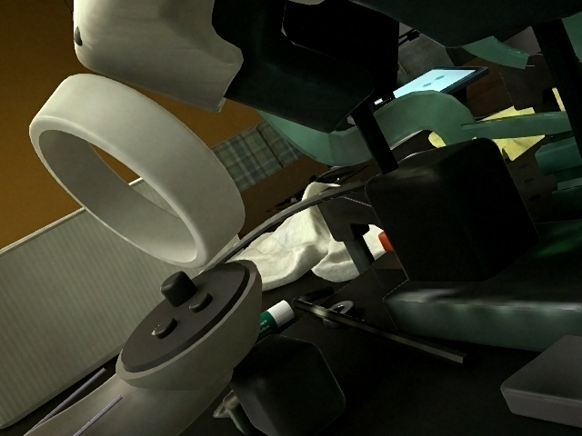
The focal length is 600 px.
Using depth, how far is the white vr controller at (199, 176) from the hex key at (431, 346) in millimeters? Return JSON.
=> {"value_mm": 111}
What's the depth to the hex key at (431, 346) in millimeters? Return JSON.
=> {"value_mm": 233}
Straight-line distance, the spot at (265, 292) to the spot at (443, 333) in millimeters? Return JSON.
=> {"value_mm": 425}
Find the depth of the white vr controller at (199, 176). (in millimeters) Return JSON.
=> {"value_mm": 201}
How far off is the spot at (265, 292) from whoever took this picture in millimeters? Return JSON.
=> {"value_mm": 647}
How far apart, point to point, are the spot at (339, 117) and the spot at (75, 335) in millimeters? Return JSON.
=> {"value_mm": 522}
